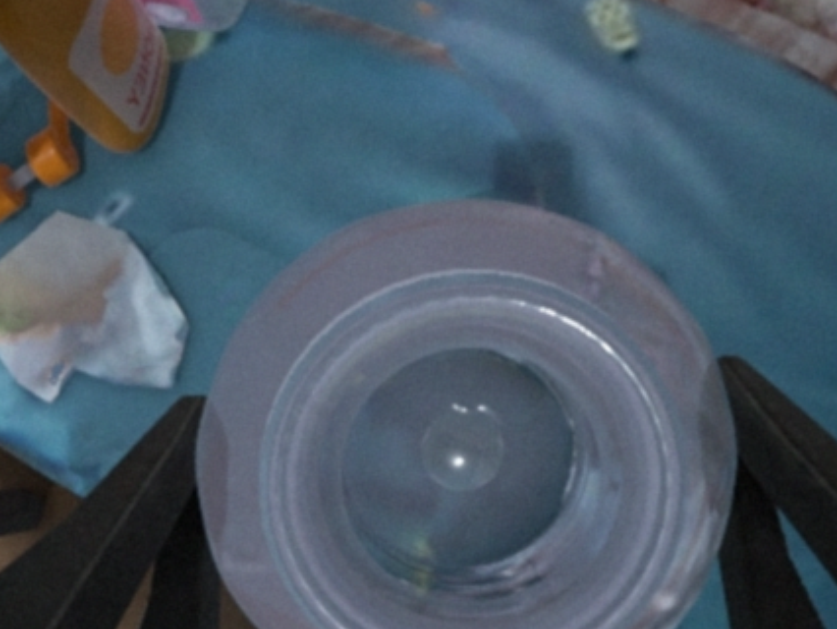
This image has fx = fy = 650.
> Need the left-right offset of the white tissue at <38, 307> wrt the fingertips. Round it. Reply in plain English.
The sideways correction needed to align the end effector with the white tissue at <38, 307> is 22 cm left.
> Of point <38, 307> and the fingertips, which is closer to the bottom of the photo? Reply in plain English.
The fingertips are nearer the bottom of the photo than point <38, 307>.
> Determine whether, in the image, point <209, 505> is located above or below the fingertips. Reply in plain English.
Point <209, 505> appears below the fingertips in the image.
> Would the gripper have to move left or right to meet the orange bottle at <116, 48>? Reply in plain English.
Relative to my fingers, the orange bottle at <116, 48> is on my left.
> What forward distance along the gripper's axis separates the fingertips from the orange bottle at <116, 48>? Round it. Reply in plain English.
Counting only the direction the gripper points, the orange bottle at <116, 48> is ahead of the jaw tips by 22 cm.
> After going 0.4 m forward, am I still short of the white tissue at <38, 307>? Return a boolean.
false
